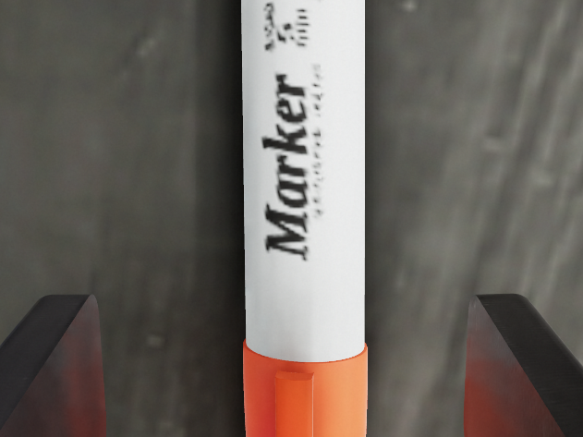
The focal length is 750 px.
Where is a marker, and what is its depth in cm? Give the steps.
Pixel: (296, 322)
Edge pixels: (242, 133), (364, 133)
Span in the image = 364 − 242 = 122 px
Physical span ≈ 2.0 cm
Depth = focal length × physical span ÷ span in the image = 750 × 2.0 ÷ 122 = 12.3 cm
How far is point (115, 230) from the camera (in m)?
0.142
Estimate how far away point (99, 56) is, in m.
0.135
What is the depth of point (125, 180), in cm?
14.0
